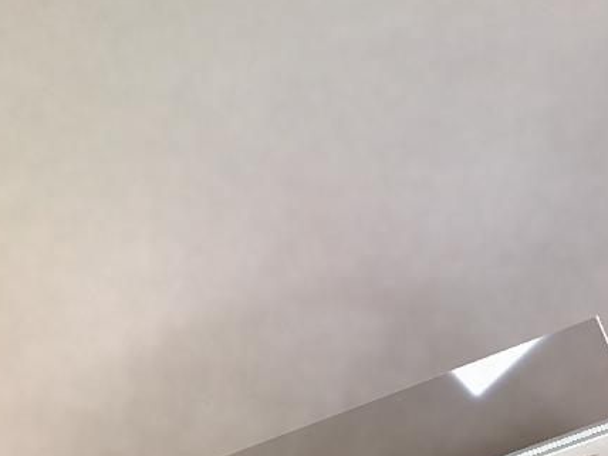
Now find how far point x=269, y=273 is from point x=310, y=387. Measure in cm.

~3.2 centimetres

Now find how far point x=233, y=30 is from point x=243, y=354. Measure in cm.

~8.7 centimetres

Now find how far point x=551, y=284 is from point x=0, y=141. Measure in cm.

~15.6 centimetres

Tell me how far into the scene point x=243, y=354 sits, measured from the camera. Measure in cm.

~25.3 centimetres

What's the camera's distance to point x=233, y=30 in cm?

~25.7 centimetres

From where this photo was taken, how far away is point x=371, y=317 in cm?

~24.7 centimetres

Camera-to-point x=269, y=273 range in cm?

~25.3 centimetres

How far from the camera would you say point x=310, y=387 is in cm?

~25.0 centimetres

